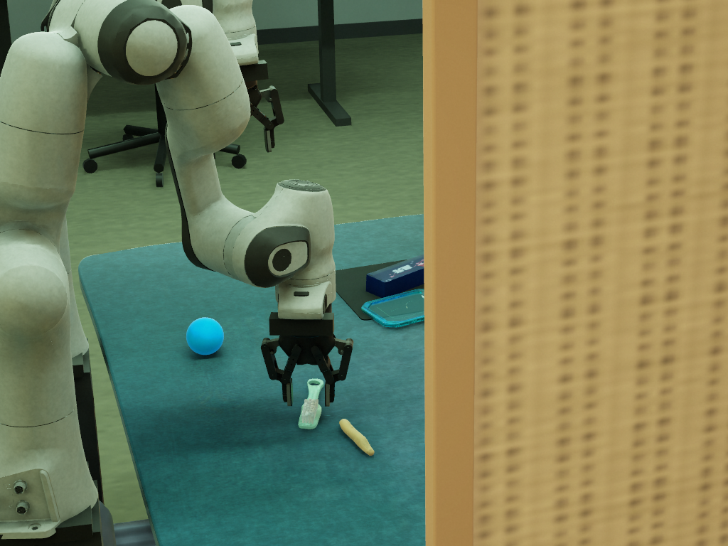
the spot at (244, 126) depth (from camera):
189cm
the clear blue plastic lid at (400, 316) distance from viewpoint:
253cm
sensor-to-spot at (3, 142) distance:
173cm
